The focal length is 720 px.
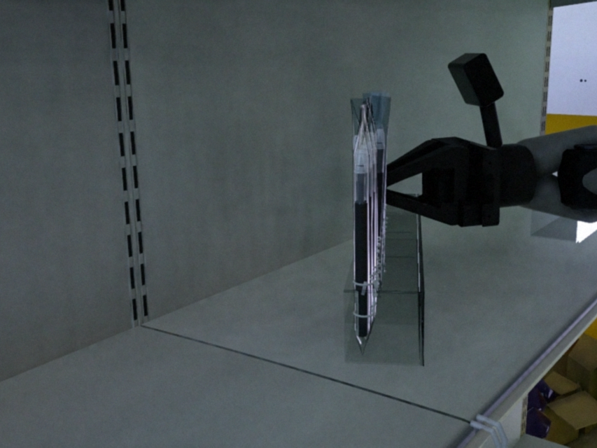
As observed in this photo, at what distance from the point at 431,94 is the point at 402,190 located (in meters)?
0.128

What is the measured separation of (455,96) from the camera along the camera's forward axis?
92.5 centimetres

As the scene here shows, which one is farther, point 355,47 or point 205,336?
point 355,47

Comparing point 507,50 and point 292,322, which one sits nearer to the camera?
point 292,322

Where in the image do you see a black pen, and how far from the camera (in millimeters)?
(362, 163), 438 millimeters

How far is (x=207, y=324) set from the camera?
537mm

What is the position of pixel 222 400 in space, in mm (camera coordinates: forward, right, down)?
(417, -44, 102)

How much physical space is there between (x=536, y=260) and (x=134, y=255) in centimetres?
36.8

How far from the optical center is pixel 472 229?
781mm

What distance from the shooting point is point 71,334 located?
0.498 metres

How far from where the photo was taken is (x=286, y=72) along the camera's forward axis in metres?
0.644

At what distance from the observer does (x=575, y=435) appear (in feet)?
7.293

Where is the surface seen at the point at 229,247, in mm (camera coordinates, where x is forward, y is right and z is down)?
(614, -59, 20)

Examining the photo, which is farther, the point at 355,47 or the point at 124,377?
the point at 355,47

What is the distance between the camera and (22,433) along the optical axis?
39.0 cm

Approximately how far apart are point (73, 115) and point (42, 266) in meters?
0.101

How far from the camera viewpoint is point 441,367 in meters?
0.449

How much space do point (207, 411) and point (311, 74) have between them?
370 millimetres
